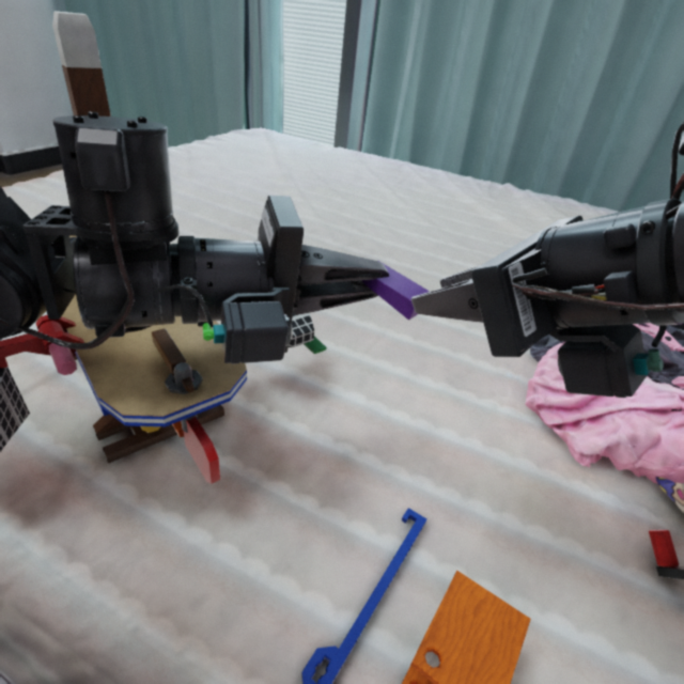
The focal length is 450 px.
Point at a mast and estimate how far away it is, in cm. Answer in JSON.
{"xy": [74, 47], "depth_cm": 29.9}
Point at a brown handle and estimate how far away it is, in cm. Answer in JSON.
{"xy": [174, 358], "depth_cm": 35.1}
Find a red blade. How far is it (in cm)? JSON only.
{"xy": [199, 439], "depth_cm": 35.6}
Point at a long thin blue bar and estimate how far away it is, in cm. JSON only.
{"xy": [366, 613], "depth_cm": 35.0}
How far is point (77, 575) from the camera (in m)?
0.362
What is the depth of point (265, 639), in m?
0.336
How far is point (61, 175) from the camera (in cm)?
109.0
